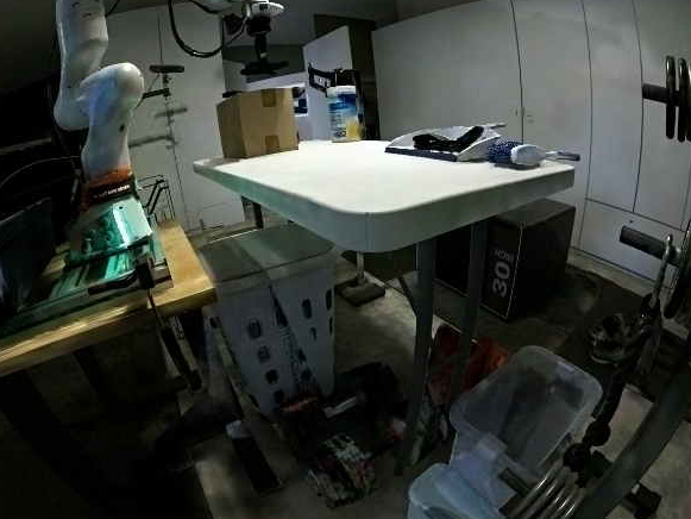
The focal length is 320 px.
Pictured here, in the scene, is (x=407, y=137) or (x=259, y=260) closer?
(x=407, y=137)

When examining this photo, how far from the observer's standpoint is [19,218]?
38.1cm

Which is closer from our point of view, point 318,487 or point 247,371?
point 318,487

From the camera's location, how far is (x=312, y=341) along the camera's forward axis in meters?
0.986

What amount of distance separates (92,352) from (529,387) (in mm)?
1360

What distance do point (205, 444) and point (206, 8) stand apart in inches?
56.57

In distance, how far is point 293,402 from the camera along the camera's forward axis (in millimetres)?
876

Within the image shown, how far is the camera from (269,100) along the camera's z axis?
91.2 centimetres

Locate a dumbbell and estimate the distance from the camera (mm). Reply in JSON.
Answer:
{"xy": [374, 393], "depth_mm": 932}

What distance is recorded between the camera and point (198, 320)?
0.757 m

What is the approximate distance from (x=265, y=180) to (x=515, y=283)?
1.275 meters

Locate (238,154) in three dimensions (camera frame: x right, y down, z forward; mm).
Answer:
(-345, -347, 978)

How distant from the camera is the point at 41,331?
35.0cm

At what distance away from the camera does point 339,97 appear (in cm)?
105.8

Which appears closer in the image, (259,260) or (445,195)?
(445,195)

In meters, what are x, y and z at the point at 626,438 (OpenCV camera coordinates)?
(1.054, 0.633, 0.740)

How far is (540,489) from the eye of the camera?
350 mm

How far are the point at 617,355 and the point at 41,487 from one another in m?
2.405
